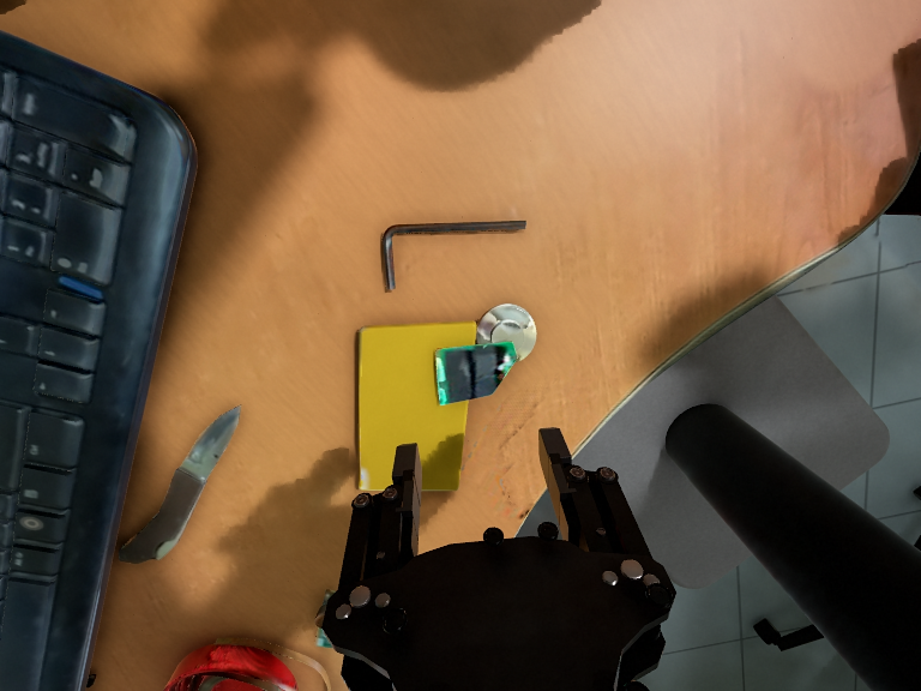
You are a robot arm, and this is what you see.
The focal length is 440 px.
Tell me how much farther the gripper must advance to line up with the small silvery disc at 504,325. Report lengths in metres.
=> 0.061 m.
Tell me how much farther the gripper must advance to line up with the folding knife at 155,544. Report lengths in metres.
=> 0.045 m.
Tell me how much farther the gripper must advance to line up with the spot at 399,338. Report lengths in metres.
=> 0.062 m.
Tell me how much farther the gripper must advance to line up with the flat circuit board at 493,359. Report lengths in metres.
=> 0.055 m.
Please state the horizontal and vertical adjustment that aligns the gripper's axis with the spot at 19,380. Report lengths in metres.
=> 0.215 m to the left, then 0.011 m up.
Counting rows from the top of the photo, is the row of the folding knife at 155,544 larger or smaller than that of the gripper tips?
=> Larger.
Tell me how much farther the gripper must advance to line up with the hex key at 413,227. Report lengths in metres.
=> 0.073 m.
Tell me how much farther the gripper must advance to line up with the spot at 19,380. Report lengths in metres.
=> 0.046 m.
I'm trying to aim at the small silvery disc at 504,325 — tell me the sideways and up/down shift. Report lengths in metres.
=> 0.017 m to the right, then 0.028 m up.
